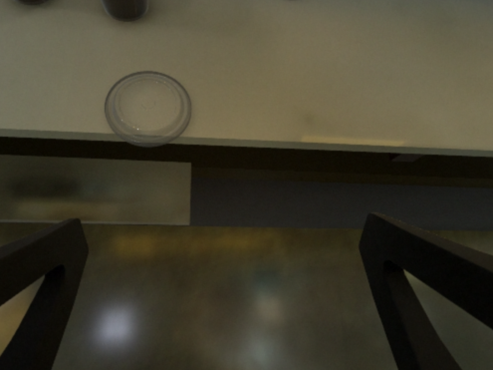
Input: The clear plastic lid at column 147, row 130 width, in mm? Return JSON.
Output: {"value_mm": 92}
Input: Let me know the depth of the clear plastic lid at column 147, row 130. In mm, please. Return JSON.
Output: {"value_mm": 322}
